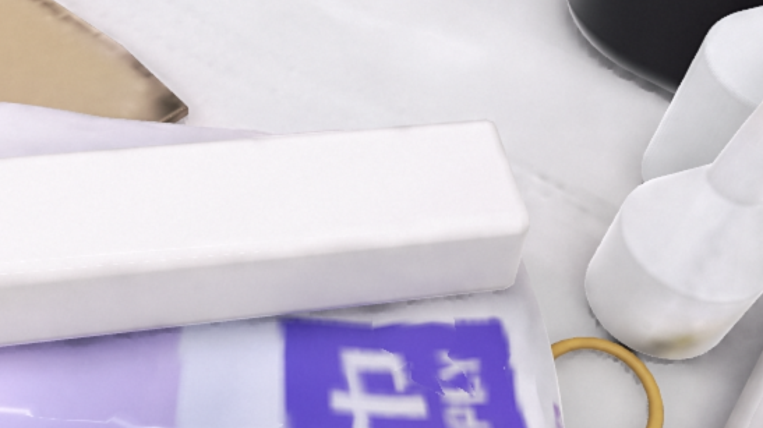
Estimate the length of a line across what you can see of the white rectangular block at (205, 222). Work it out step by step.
Physical span ≈ 3.0 cm
Edges: (199, 142), (214, 321)
Span in the image = √((214 - 199)² + (321 - 142)²) = 180 px
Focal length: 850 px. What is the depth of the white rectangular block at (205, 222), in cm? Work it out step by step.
Distance from the camera = focal length × physical span / span in the image = 850 × 3.0 / 180 = 14.2 cm
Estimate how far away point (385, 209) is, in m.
0.14
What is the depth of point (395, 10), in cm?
30.7
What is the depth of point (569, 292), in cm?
23.8
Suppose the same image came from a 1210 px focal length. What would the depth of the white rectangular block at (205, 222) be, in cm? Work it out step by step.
Distance from the camera = focal length × physical span / span in the image = 1210 × 3.0 / 180 = 20.2 cm
